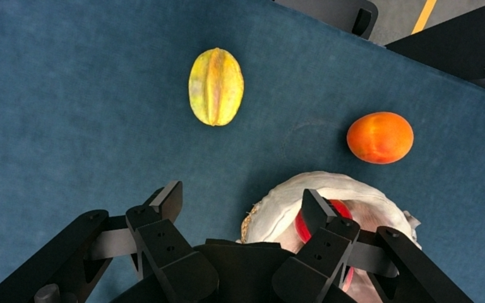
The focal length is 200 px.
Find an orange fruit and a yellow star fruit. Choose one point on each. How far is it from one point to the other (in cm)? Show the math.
Orange fruit: pixel (376, 147), depth ≈ 26.8 cm
Yellow star fruit: pixel (224, 98), depth ≈ 25.5 cm
Gap across the image ≈ 20.7 cm
Depth gap = 26.8 - 25.5 = 1.3 cm
Straight-line distance = sqrt(gap across the image^2 + depth gap^2) = sqrt(20.7^2 + 1.3^2) = 20.7 cm
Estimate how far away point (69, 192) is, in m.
0.320
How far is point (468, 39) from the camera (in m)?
0.374
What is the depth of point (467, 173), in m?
0.359
